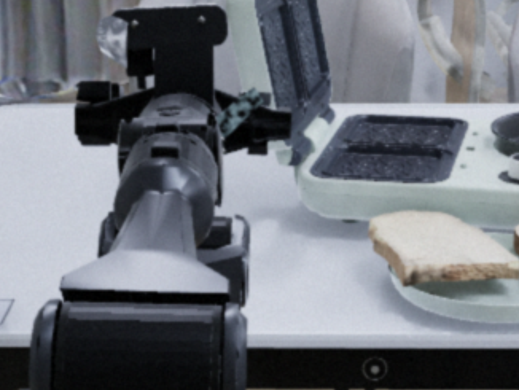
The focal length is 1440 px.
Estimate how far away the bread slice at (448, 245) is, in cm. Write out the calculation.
Real size ≈ 11.0 cm
Edges: (374, 250), (498, 243)
Size in the image = √((498 − 374)² + (250 − 243)²) = 124 px
Depth = focal length × real size ÷ size in the image = 1440 × 11.0 ÷ 124 = 127.7 cm
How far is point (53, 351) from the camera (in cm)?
65.5
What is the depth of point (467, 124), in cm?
156.1
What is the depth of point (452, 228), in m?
1.302
